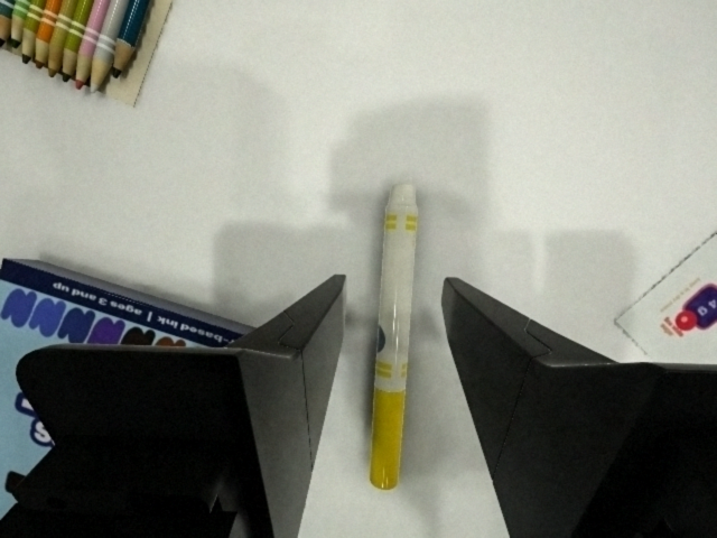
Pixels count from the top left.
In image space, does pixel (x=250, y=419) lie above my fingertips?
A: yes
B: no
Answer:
B
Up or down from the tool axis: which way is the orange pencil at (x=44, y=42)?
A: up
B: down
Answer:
A
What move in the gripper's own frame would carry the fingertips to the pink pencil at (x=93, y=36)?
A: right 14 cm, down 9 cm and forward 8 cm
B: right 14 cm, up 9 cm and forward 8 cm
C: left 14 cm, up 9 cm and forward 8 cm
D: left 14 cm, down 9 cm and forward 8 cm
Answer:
C
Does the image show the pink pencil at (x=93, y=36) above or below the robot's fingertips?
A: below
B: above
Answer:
B
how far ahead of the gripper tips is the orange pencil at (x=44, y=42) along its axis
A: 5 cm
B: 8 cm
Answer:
B
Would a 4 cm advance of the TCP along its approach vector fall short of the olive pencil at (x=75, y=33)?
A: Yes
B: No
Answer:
A
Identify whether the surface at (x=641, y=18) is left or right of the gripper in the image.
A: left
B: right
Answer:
B
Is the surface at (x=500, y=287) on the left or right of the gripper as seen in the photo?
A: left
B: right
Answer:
B
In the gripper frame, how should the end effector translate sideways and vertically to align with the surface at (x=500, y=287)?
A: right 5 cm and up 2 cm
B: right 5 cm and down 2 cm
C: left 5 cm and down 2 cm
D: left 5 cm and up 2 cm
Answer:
B
